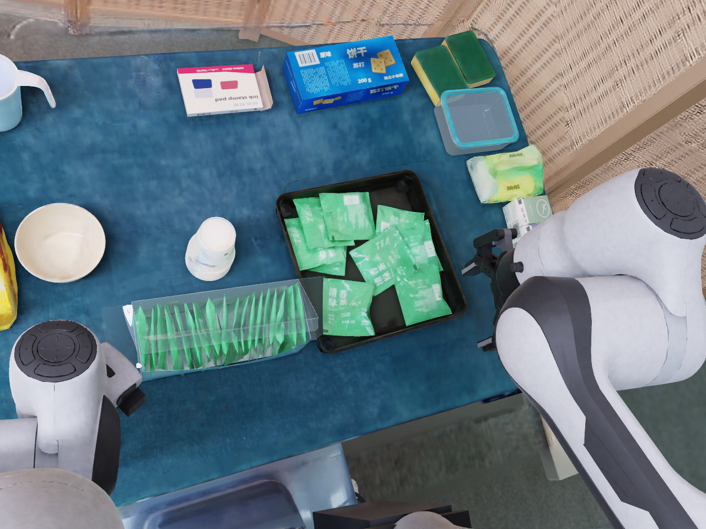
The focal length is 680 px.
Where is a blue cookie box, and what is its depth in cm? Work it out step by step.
Pixel: (325, 82)
Edge pixels: (286, 84), (402, 62)
Apparent span = sqrt((402 - 286)^2 + (84 - 62)^2) = 118 px
True span ≈ 22.0 cm
Depth = focal length * true span / apparent span = 680 * 22.0 / 118 = 126.8 cm
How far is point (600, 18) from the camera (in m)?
1.336
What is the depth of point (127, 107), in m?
1.106
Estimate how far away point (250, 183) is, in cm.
113.4
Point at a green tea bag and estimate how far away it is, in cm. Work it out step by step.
Pixel: (426, 295)
Edge pixels: (415, 271), (429, 319)
Apparent span = sqrt((429 - 415)^2 + (319 - 271)^2) = 50 px
True span ≈ 8.6 cm
Depth = focal length * true span / apparent span = 680 * 8.6 / 50 = 117.0 cm
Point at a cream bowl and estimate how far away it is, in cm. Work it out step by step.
Pixel: (75, 230)
Edge pixels: (59, 202), (59, 282)
Apparent span = 282 - 202 = 80 px
True span ≈ 11.9 cm
Depth = focal length * true span / apparent span = 680 * 11.9 / 80 = 101.2 cm
